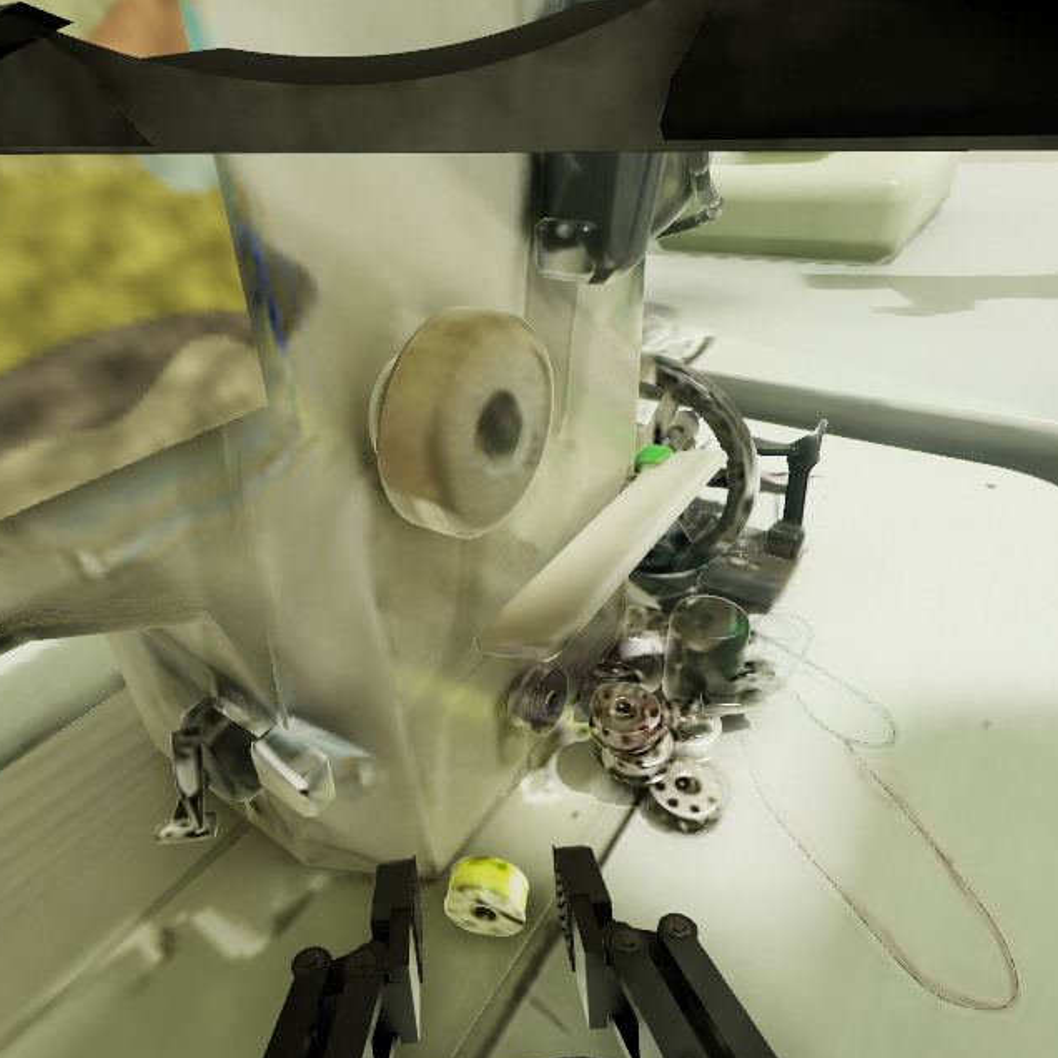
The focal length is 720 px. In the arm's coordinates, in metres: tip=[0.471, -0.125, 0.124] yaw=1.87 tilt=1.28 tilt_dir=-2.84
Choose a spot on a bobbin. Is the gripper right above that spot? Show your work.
Bobbin: pixel (486, 885)
Where the gripper would land: (491, 949)
Offset right in the picture: about 0.001 m
Offset up in the picture: about 0.005 m
Picture right, in the arm's axes = (cos(yaw), sin(yaw)) = (cos(1.87), sin(1.87)) = (-0.295, 0.956)
Picture up, in the arm's axes = (-sin(yaw), cos(yaw)) = (-0.956, -0.295)
Move = offset right * picture right + offset up * picture up = 0.001 * (-0.295, 0.956) + 0.005 * (-0.956, -0.295) = (-0.005, -0.001) m
Target = tip + move = (0.471, -0.125) + (-0.005, -0.001) = (0.466, -0.126) m
Length of the move = sqrt((-0.005)^2 + (-0.001)^2) = 0.005 m
Lined up (within 0.02 m)? 0.005 < 0.02, so yes
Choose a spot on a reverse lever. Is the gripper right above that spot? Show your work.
Reverse lever: pixel (559, 613)
Where the gripper would land: (491, 949)
Offset right in the picture: about 0.022 m
Offset up in the picture: about 0.028 m
Picture right, in the arm's axes = (cos(yaw), sin(yaw)) = (cos(1.87), sin(1.87)) = (-0.295, 0.956)
Picture up, in the arm's axes = (-sin(yaw), cos(yaw)) = (-0.956, -0.295)
Move = offset right * picture right + offset up * picture up = 0.022 * (-0.295, 0.956) + 0.028 * (-0.956, -0.295) = (-0.033, 0.013) m
Target = tip + move = (0.471, -0.125) + (-0.033, 0.013) = (0.438, -0.112) m
Length of the move = sqrt((-0.033)^2 + 0.013^2) = 0.035 m
Lined up (within 0.02 m)? 0.035 >= 0.02, so no
